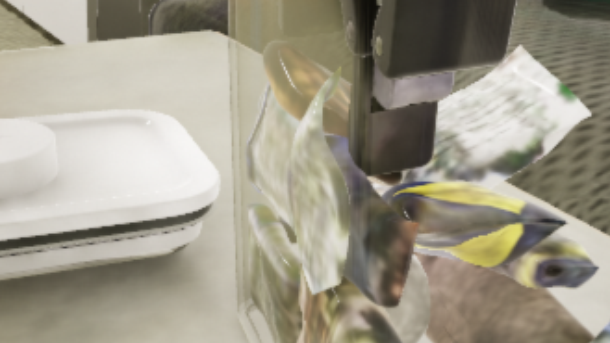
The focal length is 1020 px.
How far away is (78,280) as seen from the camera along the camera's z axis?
374mm

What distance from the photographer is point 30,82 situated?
1.940 feet

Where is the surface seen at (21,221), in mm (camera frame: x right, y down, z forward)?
(-95, 16, 344)

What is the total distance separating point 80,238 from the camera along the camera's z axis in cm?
35.6

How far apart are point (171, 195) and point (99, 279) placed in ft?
0.138

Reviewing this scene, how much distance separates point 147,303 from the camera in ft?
1.184

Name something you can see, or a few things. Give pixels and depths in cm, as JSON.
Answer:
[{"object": "clear storage bin", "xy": [503, 215], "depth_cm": 19.9}]

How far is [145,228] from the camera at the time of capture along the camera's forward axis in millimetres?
364

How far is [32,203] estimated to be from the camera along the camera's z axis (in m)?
0.364

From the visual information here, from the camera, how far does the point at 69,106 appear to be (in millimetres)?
554

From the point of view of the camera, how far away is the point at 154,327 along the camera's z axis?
1.135 feet

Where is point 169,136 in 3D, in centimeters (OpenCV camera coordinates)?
(-5.6, -1.5, 42.2)
